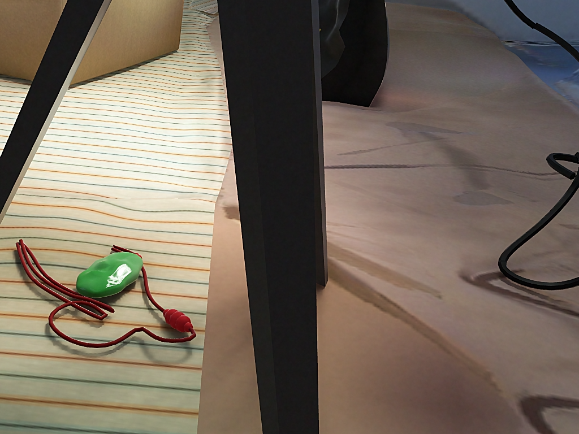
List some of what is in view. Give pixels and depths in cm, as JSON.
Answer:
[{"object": "green jade pendant", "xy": [88, 283], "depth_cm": 21.4}]

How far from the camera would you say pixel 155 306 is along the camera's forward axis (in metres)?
0.21

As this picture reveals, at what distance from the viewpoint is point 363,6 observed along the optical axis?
0.41m

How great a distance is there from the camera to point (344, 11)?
1.350 feet

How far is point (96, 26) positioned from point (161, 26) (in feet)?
1.12

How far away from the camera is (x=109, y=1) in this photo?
16.2 cm

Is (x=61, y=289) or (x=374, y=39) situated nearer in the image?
(x=61, y=289)

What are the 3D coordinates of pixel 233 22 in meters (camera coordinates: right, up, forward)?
(-0.011, 0.039, 0.135)

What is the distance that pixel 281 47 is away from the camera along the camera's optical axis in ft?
0.45

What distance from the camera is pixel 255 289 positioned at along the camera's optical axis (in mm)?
144

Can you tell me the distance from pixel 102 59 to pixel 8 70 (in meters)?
0.06

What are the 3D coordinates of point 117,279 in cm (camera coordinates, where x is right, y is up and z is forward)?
(-5.6, -2.0, 21.8)

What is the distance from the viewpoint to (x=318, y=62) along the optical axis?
186mm

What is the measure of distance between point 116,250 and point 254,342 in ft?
0.36

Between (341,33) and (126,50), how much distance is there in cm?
14.9

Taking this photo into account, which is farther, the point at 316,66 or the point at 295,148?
the point at 316,66

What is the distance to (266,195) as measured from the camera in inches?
5.46

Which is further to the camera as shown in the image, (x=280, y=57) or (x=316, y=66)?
(x=316, y=66)
